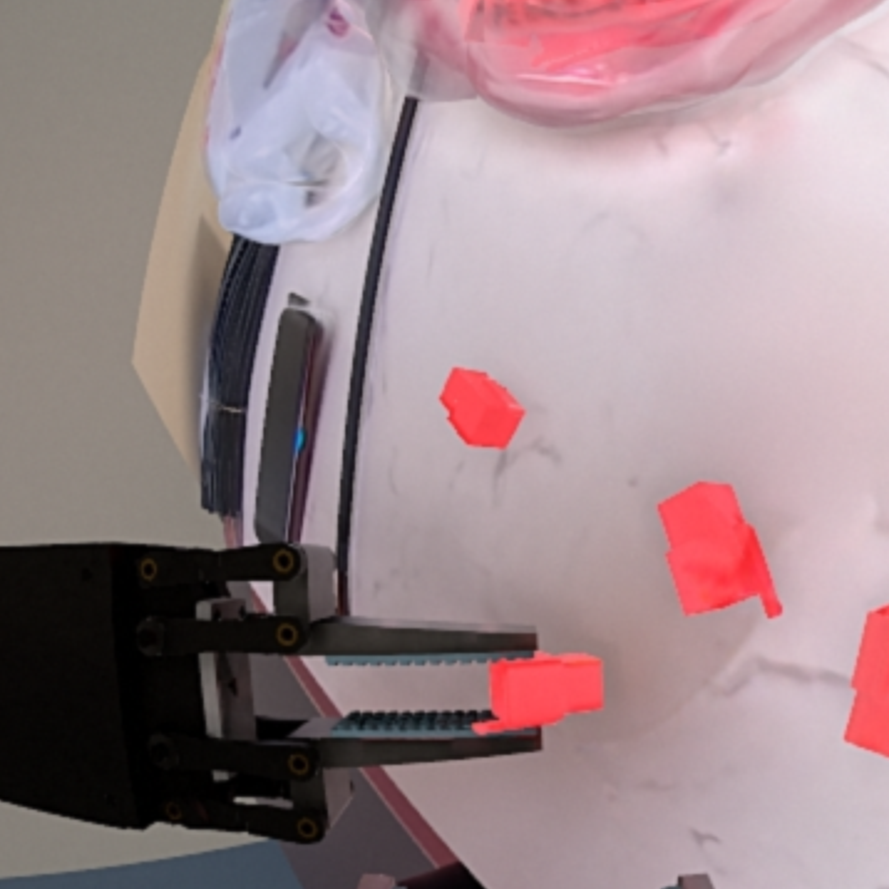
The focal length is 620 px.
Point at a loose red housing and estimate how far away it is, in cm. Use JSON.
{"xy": [716, 545], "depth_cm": 13.7}
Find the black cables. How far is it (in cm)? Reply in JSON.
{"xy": [239, 353], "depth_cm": 48.1}
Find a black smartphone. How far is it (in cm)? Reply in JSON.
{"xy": [311, 343], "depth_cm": 33.9}
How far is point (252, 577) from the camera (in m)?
0.161
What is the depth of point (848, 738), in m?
0.113
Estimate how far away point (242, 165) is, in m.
0.346
